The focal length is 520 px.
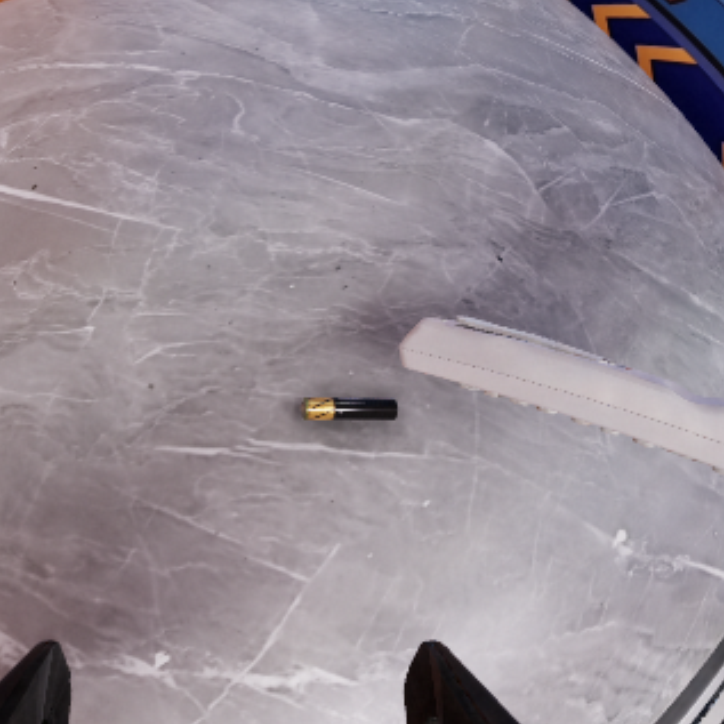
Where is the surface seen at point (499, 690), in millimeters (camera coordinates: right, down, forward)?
(77, 153, 215)

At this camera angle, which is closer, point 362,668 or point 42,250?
point 362,668

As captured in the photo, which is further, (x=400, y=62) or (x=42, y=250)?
(x=400, y=62)

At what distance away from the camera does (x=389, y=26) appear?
38.3 centimetres

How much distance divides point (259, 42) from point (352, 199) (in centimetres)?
16.0

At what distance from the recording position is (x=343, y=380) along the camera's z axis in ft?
0.808

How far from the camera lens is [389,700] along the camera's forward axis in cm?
19.9

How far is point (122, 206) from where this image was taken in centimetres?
24.7

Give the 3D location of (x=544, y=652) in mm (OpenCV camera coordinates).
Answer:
(102, 140, 229)

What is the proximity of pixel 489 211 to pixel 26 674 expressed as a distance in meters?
0.328

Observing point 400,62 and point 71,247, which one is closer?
point 71,247

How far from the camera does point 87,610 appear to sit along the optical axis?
174 mm

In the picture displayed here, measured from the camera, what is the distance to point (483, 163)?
337mm

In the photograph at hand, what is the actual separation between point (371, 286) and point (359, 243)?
2.7 cm

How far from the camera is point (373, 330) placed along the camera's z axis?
0.857 feet

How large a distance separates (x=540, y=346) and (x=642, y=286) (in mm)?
230

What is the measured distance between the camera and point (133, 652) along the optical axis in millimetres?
174
